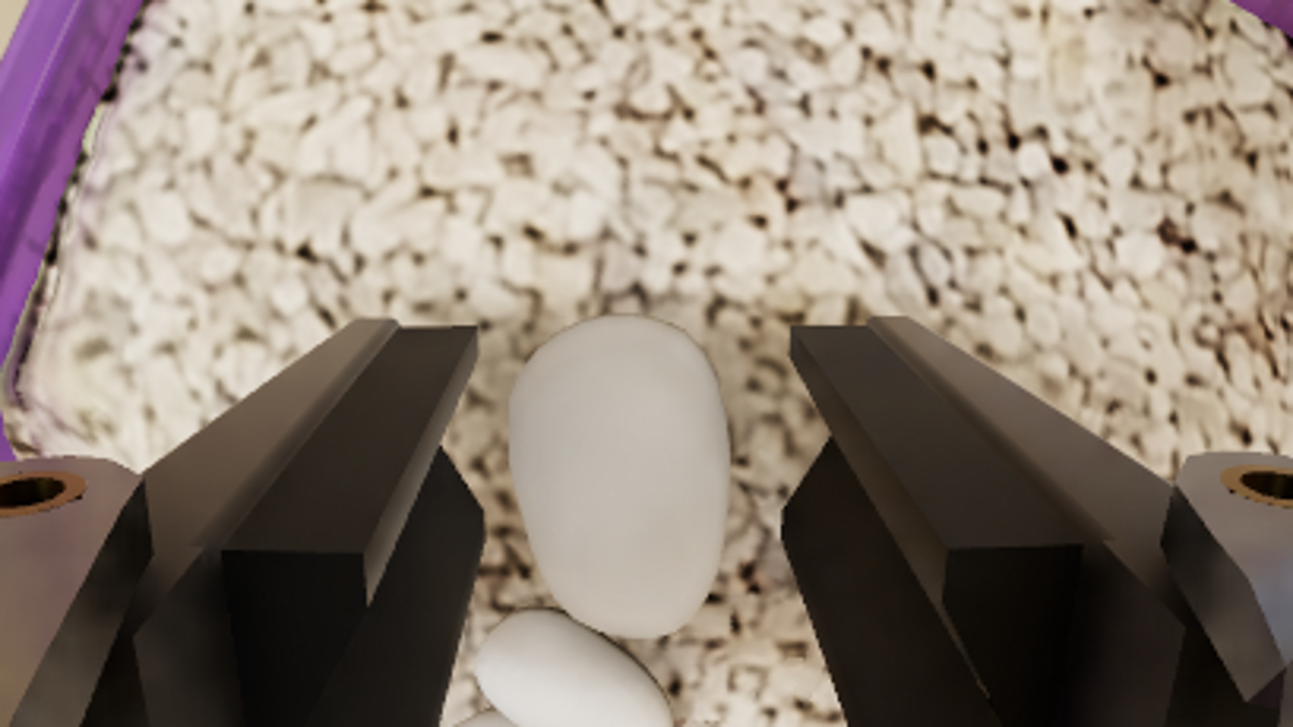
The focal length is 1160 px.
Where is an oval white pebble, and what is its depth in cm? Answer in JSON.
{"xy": [643, 532], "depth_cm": 10.9}
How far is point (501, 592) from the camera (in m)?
0.127
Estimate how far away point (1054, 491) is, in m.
0.062
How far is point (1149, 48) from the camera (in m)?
0.124
